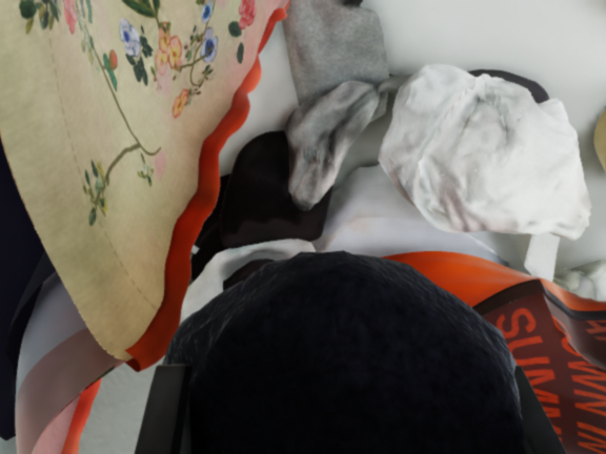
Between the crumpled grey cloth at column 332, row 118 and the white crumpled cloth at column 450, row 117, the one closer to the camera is the white crumpled cloth.
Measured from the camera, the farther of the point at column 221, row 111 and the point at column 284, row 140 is the point at column 284, row 140.
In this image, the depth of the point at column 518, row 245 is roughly 55.6 cm.
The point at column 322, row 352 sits 10.4 cm from the camera.
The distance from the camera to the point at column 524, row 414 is 11.5 cm.
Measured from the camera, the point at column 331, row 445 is 10.1 cm away.
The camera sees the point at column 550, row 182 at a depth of 44.2 cm.
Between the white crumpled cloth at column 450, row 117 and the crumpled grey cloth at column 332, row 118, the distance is 11.2 cm.
